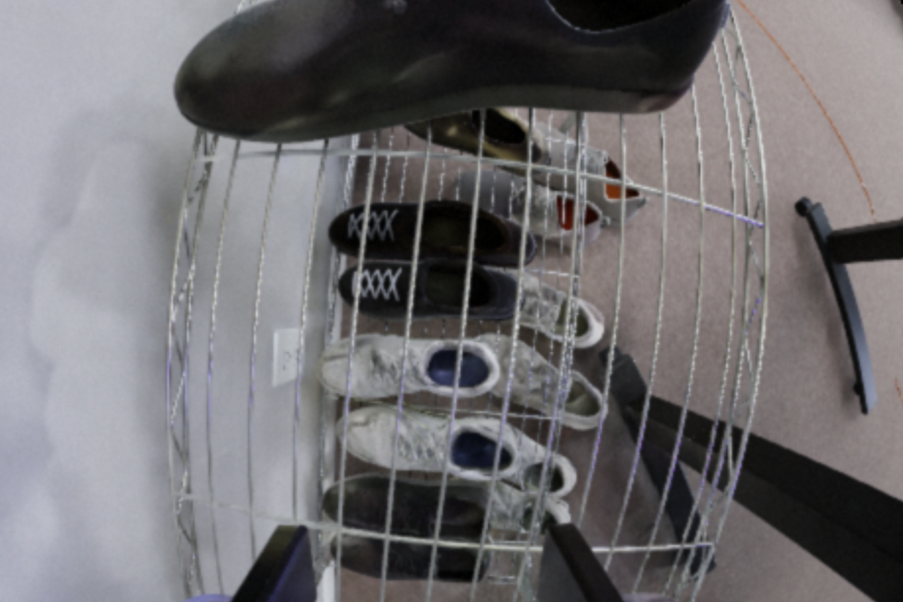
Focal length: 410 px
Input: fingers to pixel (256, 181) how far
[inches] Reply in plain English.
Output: Measured at the fingertips, my distance to pixel (256, 181) is 17.0 in.
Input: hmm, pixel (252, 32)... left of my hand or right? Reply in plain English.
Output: From the hand's current position, pixel (252, 32) is to the left.
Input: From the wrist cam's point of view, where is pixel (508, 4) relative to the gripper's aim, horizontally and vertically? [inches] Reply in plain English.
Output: Pointing the fingers straight at pixel (508, 4) calls for a shift of 1.5 in to the right and 7.8 in up.
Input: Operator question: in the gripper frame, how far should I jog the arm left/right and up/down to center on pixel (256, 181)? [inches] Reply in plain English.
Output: The sideways and vertical offset from the gripper's axis to pixel (256, 181) is 7.2 in to the left and 8.2 in up.
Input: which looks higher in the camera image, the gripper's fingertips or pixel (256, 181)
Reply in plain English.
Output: In the camera image, pixel (256, 181) appears higher than the gripper's fingertips.
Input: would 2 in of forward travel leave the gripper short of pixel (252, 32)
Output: yes
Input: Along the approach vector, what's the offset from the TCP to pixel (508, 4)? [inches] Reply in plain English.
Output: Moving straight along its axis, the tool tip reaches the level of pixel (508, 4) after 2.4 in.
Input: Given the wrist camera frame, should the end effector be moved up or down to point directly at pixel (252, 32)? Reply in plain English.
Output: As shown by the wrist cam, the gripper reaches pixel (252, 32) in aim by moving up.
